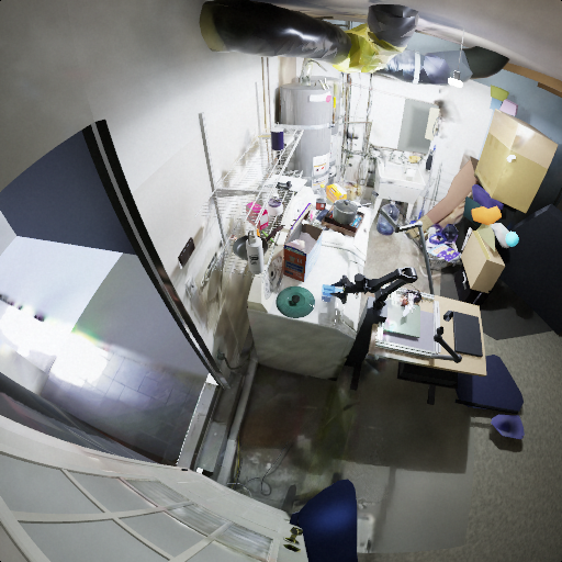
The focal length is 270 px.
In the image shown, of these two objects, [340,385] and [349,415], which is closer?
[349,415]

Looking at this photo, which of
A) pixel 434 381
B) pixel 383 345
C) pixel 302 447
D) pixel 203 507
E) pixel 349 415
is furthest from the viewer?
pixel 349 415

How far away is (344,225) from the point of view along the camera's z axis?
6.988ft

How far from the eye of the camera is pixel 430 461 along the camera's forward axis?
5.554ft

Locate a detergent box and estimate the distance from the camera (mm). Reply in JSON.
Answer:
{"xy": [300, 246], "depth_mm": 1638}

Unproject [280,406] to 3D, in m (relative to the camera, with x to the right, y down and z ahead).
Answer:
(-0.005, 1.048, 2.116)

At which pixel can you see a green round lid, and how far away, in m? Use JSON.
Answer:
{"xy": [300, 298], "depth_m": 1.722}

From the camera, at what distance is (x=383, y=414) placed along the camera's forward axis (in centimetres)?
201.9

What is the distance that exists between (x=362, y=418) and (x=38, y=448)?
2.188 metres

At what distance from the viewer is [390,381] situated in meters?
2.208

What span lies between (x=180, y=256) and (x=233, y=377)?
137.0cm

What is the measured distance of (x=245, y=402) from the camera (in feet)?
7.021

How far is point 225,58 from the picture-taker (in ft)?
3.616

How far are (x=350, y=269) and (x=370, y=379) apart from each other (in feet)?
3.469

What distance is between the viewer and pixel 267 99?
1884 mm

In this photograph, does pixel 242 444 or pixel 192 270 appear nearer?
pixel 192 270

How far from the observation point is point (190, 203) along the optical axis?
1.175 metres

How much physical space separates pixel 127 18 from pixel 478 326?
2523mm

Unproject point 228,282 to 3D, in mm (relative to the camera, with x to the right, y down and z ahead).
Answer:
(-360, 11, 1866)
